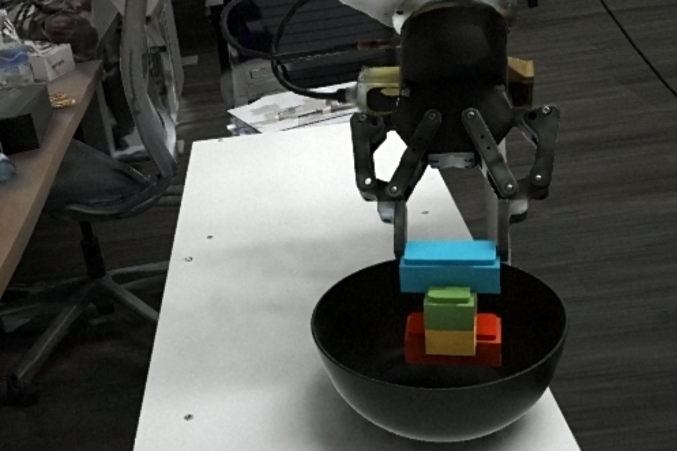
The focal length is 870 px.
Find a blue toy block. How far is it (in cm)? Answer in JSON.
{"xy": [429, 266], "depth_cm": 56.6}
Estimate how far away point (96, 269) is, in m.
2.290
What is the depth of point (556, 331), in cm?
58.6
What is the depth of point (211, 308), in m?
0.773
